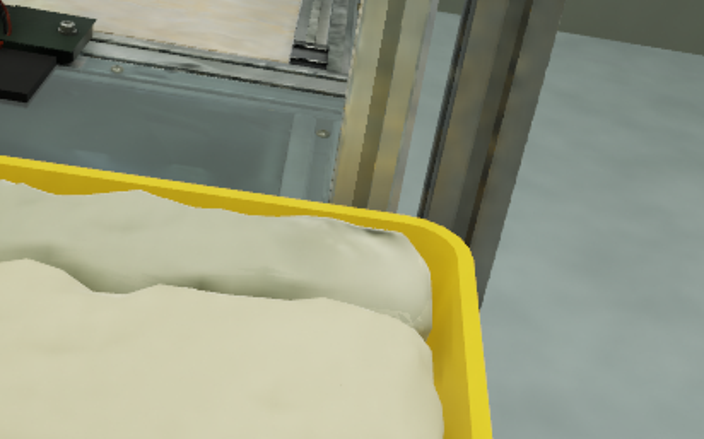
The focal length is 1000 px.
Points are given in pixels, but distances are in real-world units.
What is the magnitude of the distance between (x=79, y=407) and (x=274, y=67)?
51.7cm

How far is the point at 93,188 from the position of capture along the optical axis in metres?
0.452

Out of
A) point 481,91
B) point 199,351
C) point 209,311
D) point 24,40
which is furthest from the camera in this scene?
point 24,40

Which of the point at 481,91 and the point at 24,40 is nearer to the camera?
the point at 481,91

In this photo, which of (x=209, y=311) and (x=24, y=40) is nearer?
(x=209, y=311)

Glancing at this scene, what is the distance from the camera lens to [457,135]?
480 mm

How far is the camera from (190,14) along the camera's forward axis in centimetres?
85.1

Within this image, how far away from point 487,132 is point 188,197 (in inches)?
5.87

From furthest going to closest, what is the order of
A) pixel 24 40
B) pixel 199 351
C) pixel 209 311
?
pixel 24 40 → pixel 209 311 → pixel 199 351

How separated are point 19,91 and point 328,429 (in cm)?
43.1

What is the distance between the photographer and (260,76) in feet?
2.501

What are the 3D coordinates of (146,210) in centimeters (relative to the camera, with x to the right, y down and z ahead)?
(-8.3, -0.3, 41.1)

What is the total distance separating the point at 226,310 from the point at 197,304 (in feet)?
0.033

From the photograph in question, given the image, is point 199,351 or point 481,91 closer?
point 199,351

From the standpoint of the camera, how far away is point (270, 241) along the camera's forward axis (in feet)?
1.312

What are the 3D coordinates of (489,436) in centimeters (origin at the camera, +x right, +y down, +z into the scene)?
(4.7, 7.4, 33.9)

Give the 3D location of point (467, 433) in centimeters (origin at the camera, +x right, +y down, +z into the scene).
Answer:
(4.0, 7.4, 34.5)

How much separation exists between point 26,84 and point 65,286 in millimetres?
355

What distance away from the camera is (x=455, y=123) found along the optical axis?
0.477 meters

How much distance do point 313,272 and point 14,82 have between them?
1.170 ft

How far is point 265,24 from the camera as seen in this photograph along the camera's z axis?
2.820 feet

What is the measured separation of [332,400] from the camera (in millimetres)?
314

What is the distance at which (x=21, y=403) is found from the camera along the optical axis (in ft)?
0.963
